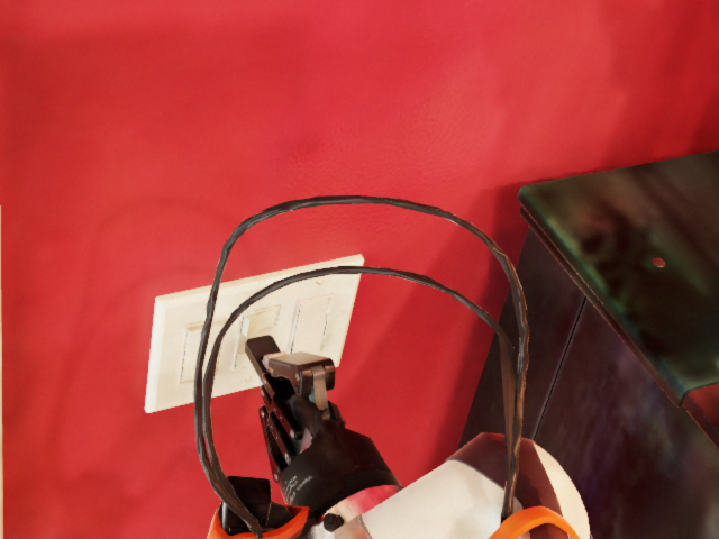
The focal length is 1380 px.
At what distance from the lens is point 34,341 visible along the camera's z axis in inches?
38.42

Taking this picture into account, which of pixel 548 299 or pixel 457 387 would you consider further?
pixel 457 387

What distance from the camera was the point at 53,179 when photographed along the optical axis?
884 mm

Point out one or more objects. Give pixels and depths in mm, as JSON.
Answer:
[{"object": "light switch", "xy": [252, 326], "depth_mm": 1053}]

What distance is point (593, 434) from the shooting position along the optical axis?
105.7 cm

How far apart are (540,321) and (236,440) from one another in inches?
10.90

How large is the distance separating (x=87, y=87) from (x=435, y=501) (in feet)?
1.074

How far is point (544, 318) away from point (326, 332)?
0.173 metres

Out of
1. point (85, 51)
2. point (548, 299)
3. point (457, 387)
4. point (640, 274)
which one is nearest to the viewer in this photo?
point (85, 51)

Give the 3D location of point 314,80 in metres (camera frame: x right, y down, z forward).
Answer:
(-0.031, -0.127, 0.928)

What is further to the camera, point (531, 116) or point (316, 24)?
point (531, 116)

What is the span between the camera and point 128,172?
2.982 feet

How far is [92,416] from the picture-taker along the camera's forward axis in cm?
105.9

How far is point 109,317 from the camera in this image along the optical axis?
0.994 meters

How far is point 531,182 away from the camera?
111.1cm

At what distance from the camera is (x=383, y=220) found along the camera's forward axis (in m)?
1.059

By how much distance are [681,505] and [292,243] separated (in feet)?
1.107

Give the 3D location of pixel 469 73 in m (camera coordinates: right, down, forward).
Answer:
(0.078, -0.140, 0.992)
